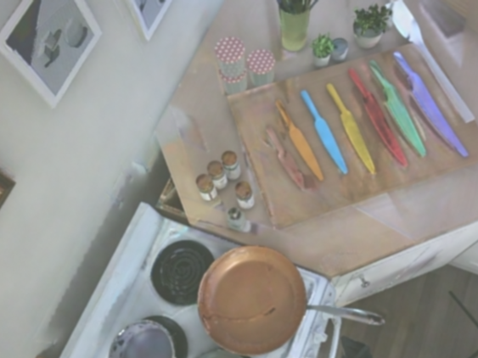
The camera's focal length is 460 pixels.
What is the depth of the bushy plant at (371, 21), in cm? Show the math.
Real size ≈ 13.4 cm
Edge pixels: (371, 4), (371, 47)
Size in pixels = 47 − 4 = 43 px
Depth = focal length × real size / size in pixels = 460 × 13.4 / 43 = 143.3 cm
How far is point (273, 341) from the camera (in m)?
1.214
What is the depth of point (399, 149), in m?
1.377
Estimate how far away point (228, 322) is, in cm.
125.5
